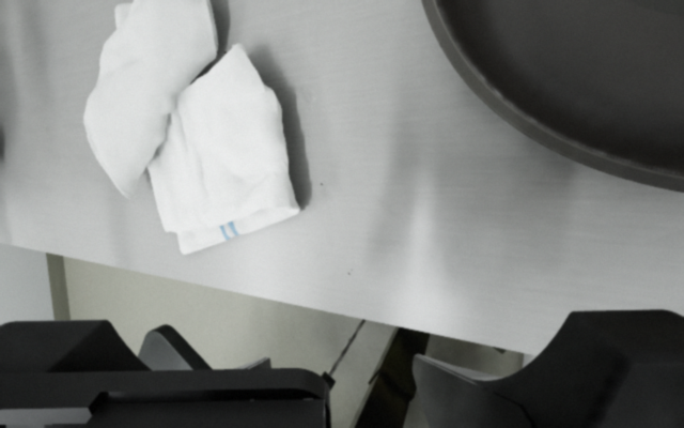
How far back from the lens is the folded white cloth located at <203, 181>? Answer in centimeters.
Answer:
About 29.5 centimeters from the camera.
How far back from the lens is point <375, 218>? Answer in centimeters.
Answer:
About 24.2 centimeters from the camera.
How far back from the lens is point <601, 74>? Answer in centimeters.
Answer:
About 17.0 centimeters from the camera.
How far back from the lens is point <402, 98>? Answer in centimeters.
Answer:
About 22.2 centimeters from the camera.
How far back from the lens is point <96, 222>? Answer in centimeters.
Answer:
About 41.4 centimeters from the camera.
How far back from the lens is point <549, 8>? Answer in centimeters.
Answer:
About 17.7 centimeters from the camera.
